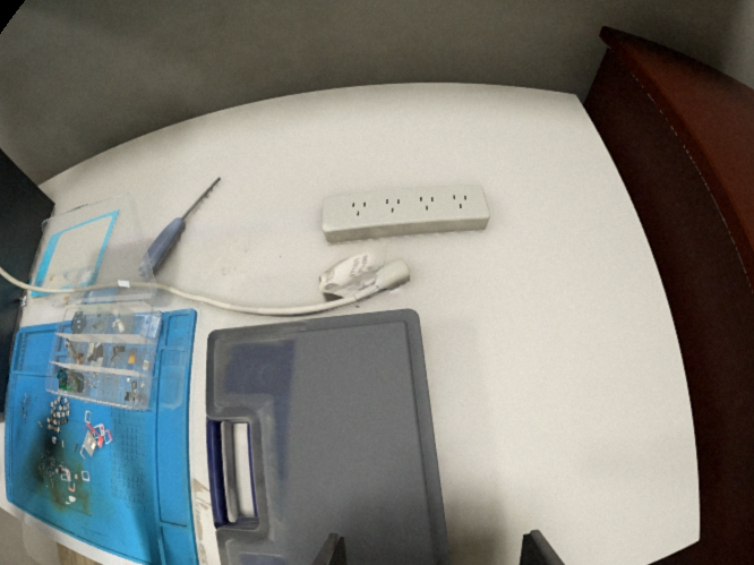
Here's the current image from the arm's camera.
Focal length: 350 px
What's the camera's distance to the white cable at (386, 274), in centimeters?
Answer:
34 cm.
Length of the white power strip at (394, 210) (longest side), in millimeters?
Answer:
177 mm.
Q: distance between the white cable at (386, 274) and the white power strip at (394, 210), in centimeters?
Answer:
7 cm.
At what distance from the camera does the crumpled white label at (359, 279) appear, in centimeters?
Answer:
35 cm.
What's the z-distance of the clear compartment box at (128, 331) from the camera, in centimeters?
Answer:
30 cm.
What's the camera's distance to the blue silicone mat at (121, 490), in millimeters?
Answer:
264 mm.
